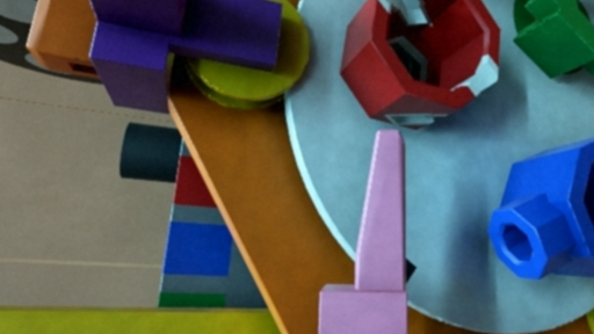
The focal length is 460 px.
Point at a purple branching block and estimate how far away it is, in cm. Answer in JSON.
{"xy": [248, 52], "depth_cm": 11.6}
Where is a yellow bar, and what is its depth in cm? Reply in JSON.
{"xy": [58, 331], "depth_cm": 12.0}
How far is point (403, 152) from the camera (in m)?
0.091
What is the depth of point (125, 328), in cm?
12.6
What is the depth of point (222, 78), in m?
0.119
